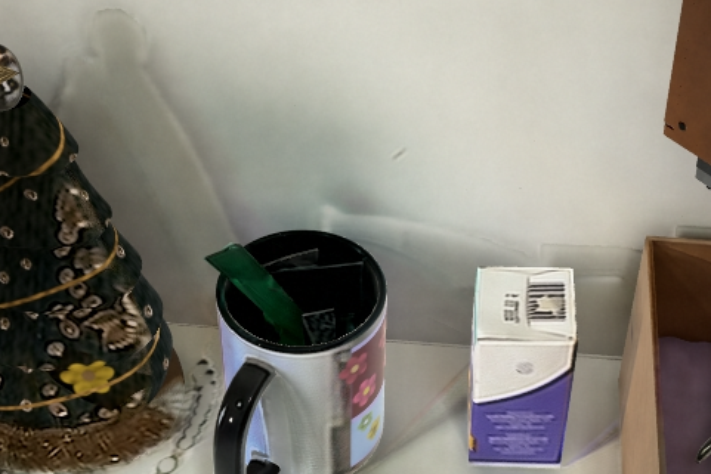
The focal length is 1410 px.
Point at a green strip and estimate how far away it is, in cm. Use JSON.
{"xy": [244, 273], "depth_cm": 67.4}
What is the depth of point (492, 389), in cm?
68.0
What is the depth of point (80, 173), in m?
0.656
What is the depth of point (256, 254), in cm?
69.6
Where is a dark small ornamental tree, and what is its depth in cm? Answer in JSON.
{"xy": [80, 362], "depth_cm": 69.2}
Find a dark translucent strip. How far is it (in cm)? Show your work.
Pixel: (288, 262)
Opposite edges: (264, 268), (317, 257)
Size in pixels = sqrt((317 - 264)^2 + (268 - 257)^2) = 54 px
True size: about 2.6 cm
Depth = focal length * true size / size in pixels = 1410 * 2.6 / 54 = 67.9 cm
